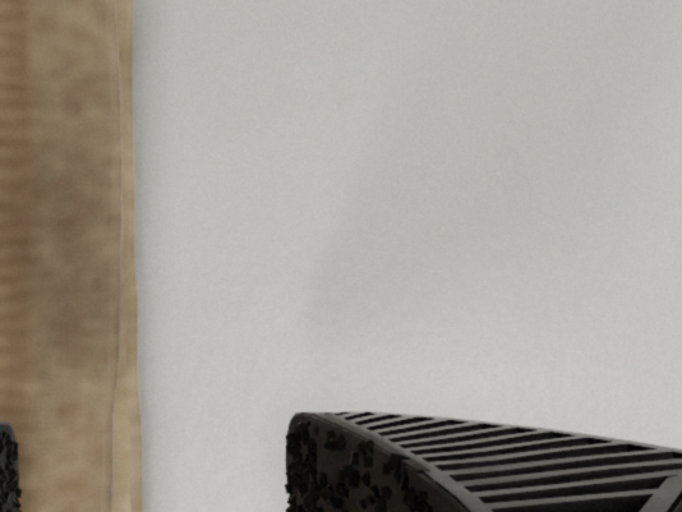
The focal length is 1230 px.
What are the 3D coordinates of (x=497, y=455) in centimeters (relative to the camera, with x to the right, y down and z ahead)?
(1.2, 1.6, 10.3)

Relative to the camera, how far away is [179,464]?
0.509ft

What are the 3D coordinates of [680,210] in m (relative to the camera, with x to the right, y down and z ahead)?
(0.050, -0.007, 0.193)

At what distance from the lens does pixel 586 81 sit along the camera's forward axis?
182 mm

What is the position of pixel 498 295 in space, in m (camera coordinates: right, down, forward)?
(0.022, 0.006, 0.178)

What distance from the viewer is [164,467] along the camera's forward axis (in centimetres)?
15.4

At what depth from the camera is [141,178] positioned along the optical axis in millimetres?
149

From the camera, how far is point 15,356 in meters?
0.138

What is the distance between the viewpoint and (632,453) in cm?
10.5

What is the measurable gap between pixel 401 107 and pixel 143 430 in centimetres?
5.5

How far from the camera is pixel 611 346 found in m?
0.189

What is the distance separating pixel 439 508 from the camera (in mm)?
90

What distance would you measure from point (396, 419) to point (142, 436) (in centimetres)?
3.9

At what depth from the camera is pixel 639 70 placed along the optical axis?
0.612 ft
